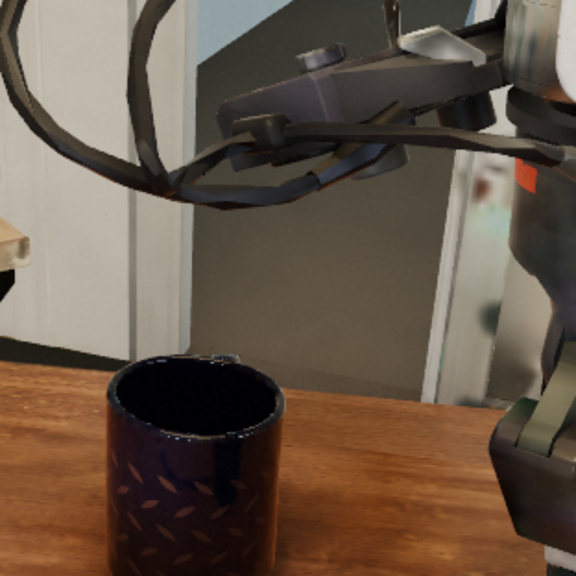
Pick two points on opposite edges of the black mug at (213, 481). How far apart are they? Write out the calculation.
Actual size ~ 8.0 cm
Edges: (105, 481), (278, 481)
Size in pixels = 278 - 105 = 173 px
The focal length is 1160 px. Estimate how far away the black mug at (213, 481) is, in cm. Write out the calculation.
Distance = focal length * actual size / size in pixels = 1160 * 8.0 / 173 = 53.6 cm
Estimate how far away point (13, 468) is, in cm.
63.9
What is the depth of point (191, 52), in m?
2.098
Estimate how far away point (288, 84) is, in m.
0.310
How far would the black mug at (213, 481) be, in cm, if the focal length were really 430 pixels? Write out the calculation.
Distance = focal length * actual size / size in pixels = 430 * 8.0 / 173 = 19.9 cm
